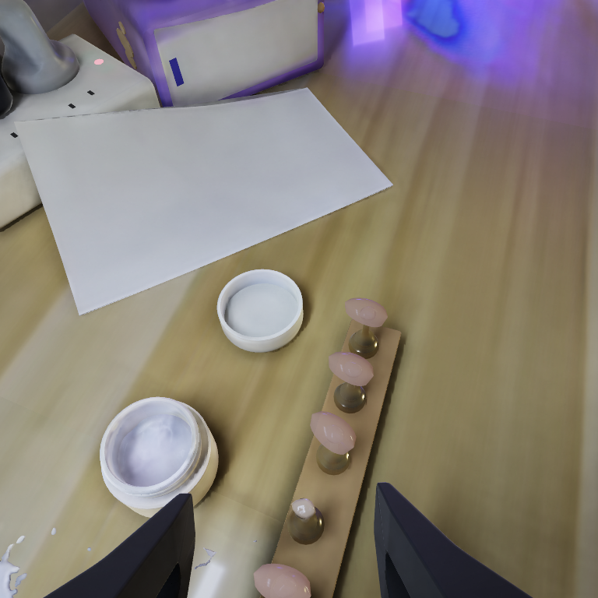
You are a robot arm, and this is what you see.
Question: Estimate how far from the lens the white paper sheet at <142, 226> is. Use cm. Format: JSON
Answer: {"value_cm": 23.1}

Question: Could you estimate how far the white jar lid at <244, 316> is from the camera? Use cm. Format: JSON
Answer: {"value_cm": 20.3}

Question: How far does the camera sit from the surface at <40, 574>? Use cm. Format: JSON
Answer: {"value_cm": 15.7}

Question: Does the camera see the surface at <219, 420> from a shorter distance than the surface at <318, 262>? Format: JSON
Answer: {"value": true}

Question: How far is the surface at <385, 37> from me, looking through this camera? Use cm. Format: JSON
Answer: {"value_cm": 32.0}

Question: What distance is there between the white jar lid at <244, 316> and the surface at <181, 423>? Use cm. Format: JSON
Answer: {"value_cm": 5.2}

